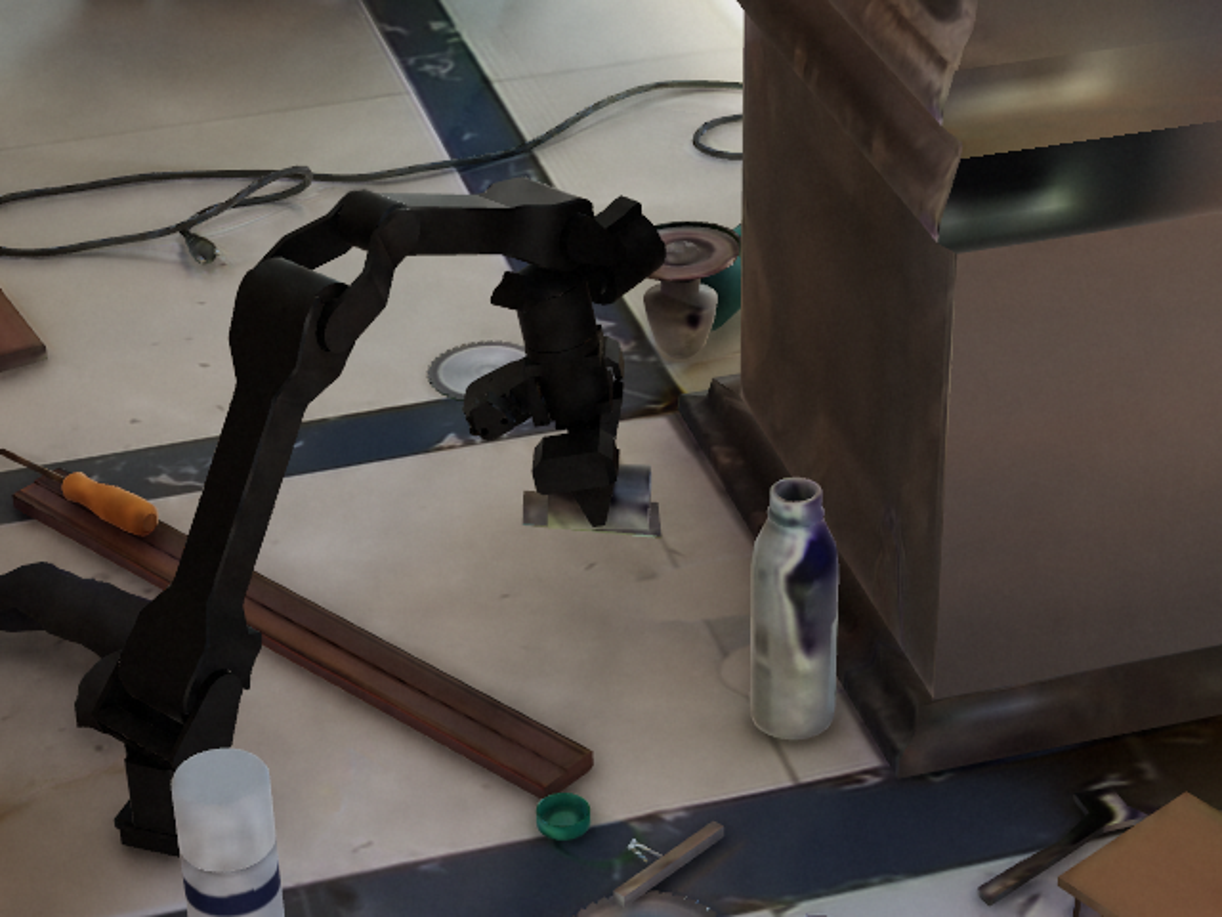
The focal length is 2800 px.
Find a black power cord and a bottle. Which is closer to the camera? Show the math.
Black power cord: pixel (201, 245), depth ≈ 267.2 cm
Bottle: pixel (789, 698), depth ≈ 201.7 cm
Depths: 201.7 < 267.2
Closer to the camera: bottle
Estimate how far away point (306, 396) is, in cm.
188.8
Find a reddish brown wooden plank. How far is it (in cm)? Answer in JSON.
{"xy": [464, 723], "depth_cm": 204.4}
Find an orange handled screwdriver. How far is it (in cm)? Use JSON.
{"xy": [123, 512], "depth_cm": 224.6}
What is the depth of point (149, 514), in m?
2.25
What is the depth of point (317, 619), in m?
2.15
